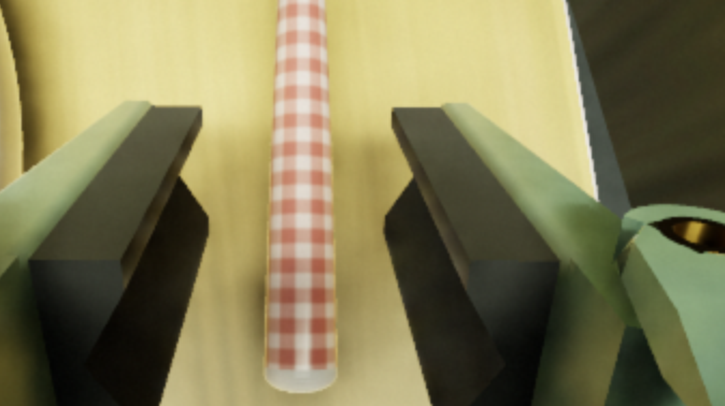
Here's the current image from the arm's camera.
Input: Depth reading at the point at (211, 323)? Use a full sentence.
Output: In camera coordinates, the point at (211, 323) has a depth of 142 millimeters.
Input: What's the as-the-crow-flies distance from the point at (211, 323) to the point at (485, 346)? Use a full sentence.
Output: The direct distance between the point at (211, 323) and the point at (485, 346) works out to 93 millimeters.
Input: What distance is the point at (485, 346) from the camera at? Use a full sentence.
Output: The z-distance from the camera to the point at (485, 346) is 63 millimeters.
